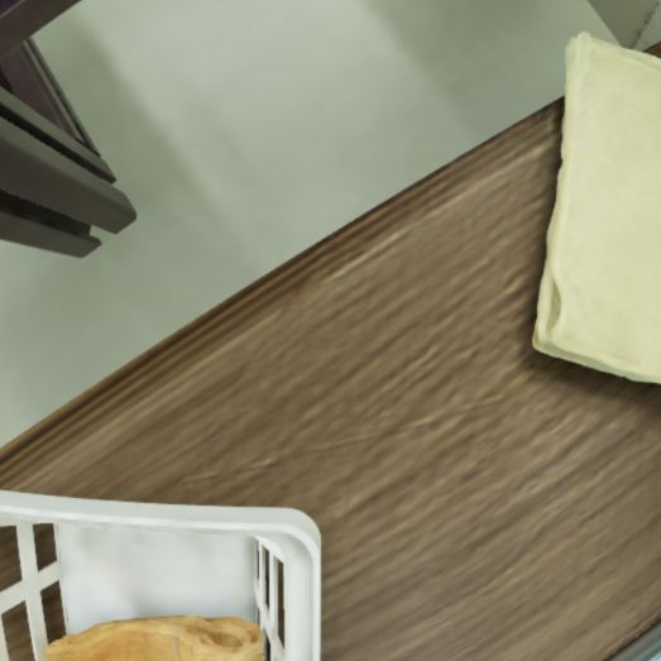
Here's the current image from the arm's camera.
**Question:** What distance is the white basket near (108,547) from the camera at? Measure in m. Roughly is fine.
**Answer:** about 0.17 metres

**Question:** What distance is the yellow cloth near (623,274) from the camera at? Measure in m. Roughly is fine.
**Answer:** about 0.17 metres

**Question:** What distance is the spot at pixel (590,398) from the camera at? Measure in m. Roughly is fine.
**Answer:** about 0.18 metres

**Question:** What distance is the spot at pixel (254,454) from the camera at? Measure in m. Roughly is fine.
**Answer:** about 0.18 metres

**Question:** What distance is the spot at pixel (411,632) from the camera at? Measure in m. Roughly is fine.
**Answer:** about 0.18 metres

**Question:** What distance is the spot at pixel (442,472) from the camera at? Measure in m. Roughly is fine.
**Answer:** about 0.18 metres

